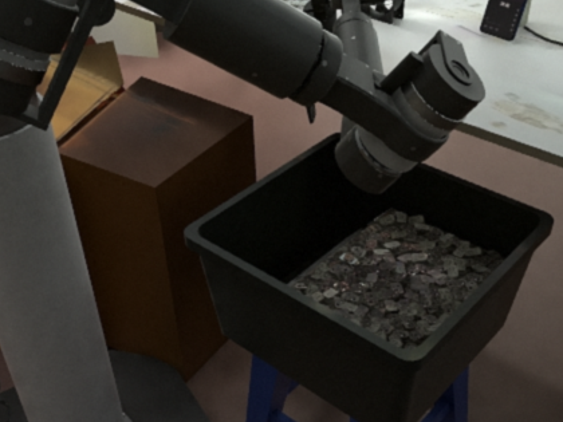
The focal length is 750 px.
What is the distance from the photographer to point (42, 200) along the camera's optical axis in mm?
1122

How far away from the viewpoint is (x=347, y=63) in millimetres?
744

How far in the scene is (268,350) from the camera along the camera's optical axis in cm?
130.2

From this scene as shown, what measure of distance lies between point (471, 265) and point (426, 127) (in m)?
0.626

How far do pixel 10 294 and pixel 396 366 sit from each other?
0.616 m

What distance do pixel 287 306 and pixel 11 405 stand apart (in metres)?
0.837

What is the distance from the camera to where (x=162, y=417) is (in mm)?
1622

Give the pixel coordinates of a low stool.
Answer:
(263, 413)

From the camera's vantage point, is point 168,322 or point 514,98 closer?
point 514,98

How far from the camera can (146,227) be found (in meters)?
1.508

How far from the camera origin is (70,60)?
0.661 m

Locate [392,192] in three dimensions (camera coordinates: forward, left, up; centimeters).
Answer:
(148.1, -21.8, 3.7)

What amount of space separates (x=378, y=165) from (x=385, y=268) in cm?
54.9

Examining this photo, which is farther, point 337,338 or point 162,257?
point 162,257

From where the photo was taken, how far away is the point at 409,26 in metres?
1.540

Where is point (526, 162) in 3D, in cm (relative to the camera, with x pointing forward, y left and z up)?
(250.2, -81.5, 16.0)

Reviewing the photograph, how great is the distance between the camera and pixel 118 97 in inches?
68.16

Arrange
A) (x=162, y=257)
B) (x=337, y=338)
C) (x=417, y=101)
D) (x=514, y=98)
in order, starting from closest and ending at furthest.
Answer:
1. (x=417, y=101)
2. (x=337, y=338)
3. (x=514, y=98)
4. (x=162, y=257)
